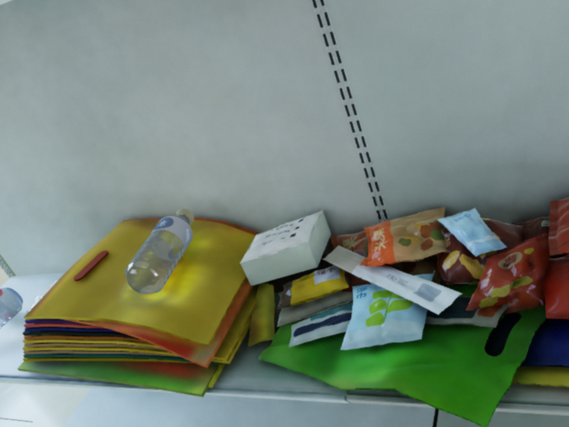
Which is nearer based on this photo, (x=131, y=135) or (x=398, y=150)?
(x=398, y=150)

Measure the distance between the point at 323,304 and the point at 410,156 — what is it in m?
0.240

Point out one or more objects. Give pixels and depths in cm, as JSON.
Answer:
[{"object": "orange snack pack", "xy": [411, 240], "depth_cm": 72.2}, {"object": "green carrier bag", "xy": [452, 383], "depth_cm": 55.5}, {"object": "small white box", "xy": [301, 249], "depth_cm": 78.2}]

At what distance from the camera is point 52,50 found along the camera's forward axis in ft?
2.809

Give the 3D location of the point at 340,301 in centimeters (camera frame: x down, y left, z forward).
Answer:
(12.3, -7.9, 75.7)

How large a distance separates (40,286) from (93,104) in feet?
1.584

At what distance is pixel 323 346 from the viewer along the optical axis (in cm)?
70.1

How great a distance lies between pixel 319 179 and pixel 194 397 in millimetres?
705

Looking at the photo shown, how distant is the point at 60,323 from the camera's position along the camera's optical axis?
0.802 m

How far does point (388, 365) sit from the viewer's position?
618 millimetres

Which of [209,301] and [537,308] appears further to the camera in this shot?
[209,301]

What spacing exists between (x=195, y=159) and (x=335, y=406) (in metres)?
0.582

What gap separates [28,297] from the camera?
1144 millimetres

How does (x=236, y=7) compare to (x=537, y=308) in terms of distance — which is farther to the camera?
(x=236, y=7)

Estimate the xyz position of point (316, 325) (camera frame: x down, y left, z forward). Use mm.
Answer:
(152, -43, 729)

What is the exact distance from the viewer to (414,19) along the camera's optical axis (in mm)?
640

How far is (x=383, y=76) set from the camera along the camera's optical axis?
693mm

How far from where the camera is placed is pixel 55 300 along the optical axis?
829 mm
